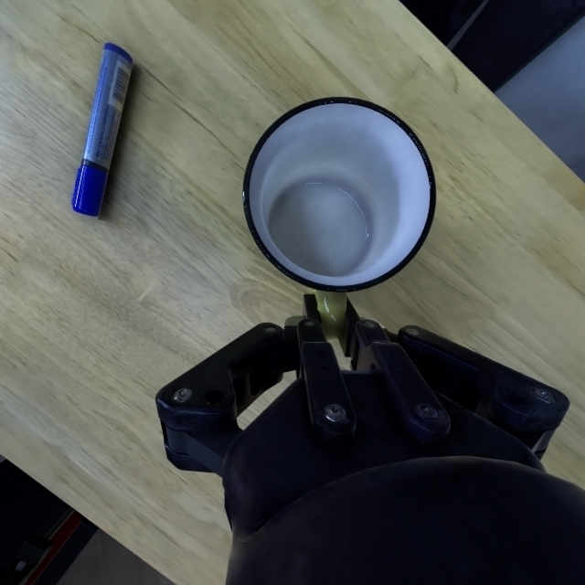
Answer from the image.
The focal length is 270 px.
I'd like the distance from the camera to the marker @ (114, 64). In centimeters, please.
20.0
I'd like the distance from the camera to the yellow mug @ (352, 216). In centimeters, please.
21.1
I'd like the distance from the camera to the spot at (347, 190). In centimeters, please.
20.9
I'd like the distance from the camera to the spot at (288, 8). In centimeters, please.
21.5
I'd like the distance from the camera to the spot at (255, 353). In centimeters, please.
10.8
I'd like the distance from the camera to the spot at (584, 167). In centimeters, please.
68.7
